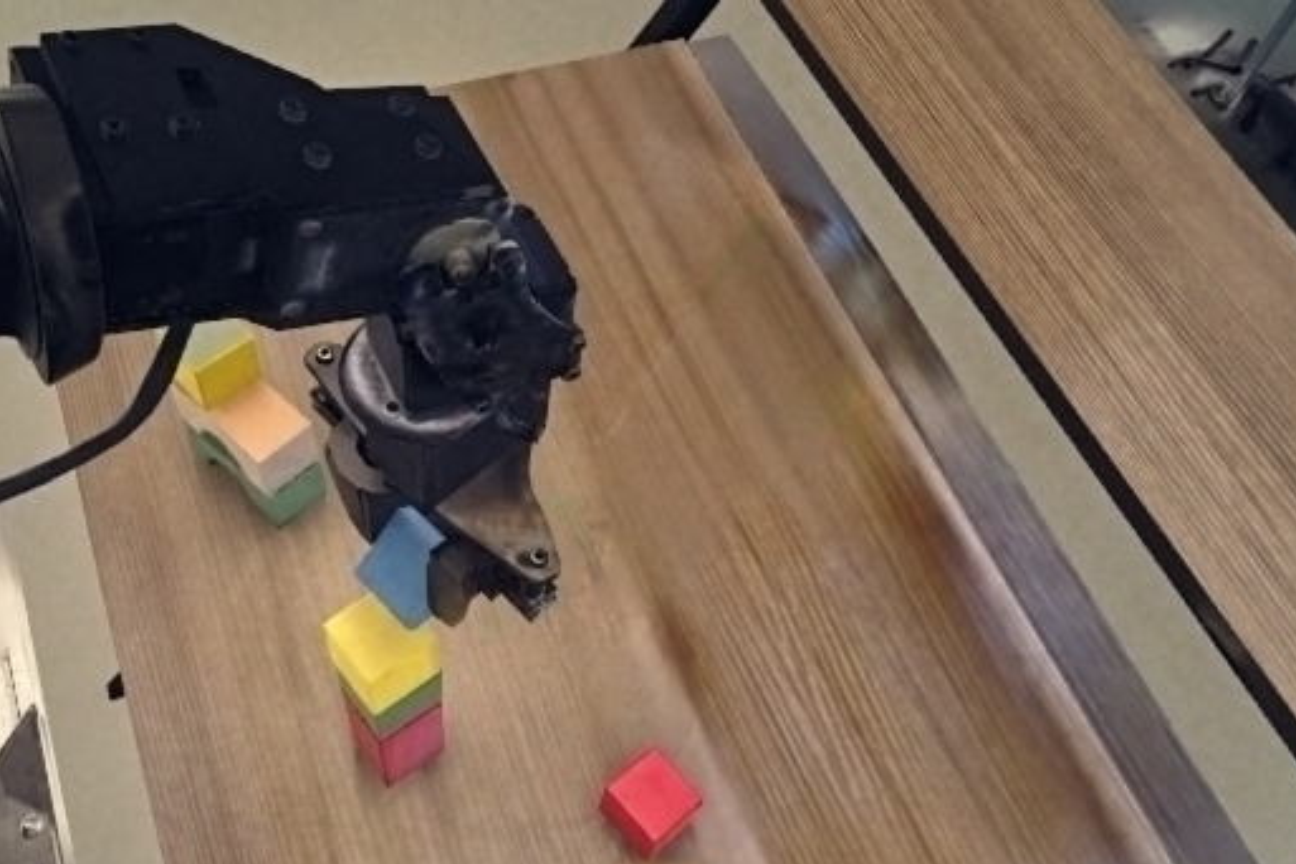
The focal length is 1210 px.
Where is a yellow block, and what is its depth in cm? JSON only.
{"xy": [382, 670], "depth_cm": 41.3}
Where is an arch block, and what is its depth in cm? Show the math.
Pixel: (271, 450)
Opposite edges: (222, 443), (272, 389)
Span in the image = sqrt((272 - 222)**2 + (443 - 389)**2) = 74 px
True span ~ 3.2 cm
Depth = focal length * true span / span in the image = 1210 * 3.2 / 74 = 52.3 cm
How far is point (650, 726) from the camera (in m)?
0.541
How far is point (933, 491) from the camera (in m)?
0.618
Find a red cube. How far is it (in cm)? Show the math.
Pixel: (658, 809)
Opposite edges: (619, 831), (681, 773)
Span in the image = sqrt((681 - 619)**2 + (831 - 773)**2) = 85 px
True span ~ 3.7 cm
Depth = focal length * true span / span in the image = 1210 * 3.7 / 85 = 52.7 cm
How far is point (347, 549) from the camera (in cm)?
56.9
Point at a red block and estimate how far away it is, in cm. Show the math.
Pixel: (400, 756)
Opposite edges: (354, 736), (444, 747)
Span in the image = sqrt((444 - 354)**2 + (747 - 736)**2) = 91 px
True span ~ 3.9 cm
Depth = focal length * true span / span in the image = 1210 * 3.9 / 91 = 51.9 cm
